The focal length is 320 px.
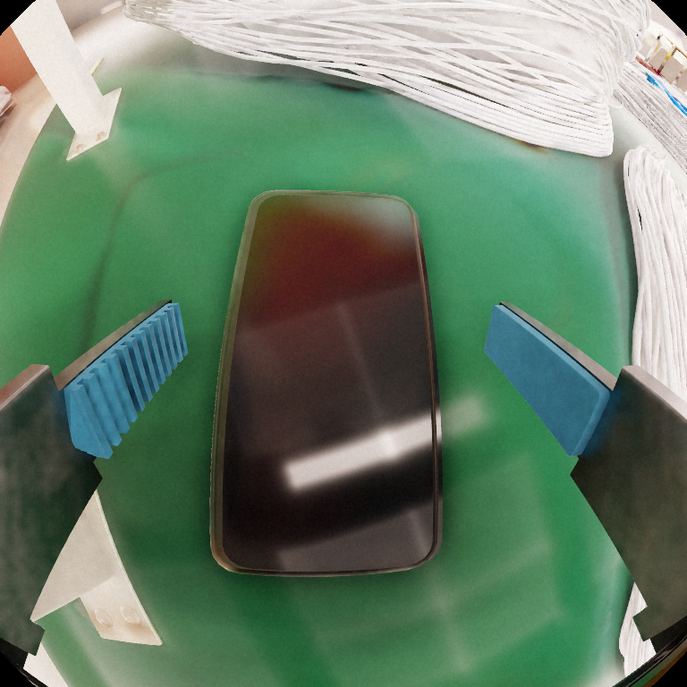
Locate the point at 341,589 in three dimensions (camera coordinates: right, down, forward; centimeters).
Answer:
(-0.1, 9.5, 9.8)

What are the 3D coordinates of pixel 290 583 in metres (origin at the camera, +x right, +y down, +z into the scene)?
(-0.021, 0.093, 0.097)

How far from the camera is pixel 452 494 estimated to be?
0.110 metres

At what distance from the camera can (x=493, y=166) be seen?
0.159 meters

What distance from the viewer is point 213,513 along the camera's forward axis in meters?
0.095

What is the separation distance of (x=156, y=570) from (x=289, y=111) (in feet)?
0.853

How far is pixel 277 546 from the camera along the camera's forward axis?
0.309ft

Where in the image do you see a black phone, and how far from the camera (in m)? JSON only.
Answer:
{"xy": [362, 364], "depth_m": 0.114}

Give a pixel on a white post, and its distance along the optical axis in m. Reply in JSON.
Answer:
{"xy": [91, 130], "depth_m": 0.162}

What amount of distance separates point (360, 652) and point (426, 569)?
4.9cm

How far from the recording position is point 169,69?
0.192m

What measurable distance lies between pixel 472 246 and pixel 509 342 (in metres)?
0.081

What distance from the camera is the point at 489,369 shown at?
124mm

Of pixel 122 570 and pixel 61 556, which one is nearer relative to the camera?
pixel 61 556

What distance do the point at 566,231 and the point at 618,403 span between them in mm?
158

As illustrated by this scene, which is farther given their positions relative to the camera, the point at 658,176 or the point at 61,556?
the point at 658,176

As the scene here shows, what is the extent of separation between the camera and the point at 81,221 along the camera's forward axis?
0.139 m

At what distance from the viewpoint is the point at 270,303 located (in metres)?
0.118

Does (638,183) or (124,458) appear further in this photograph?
(638,183)
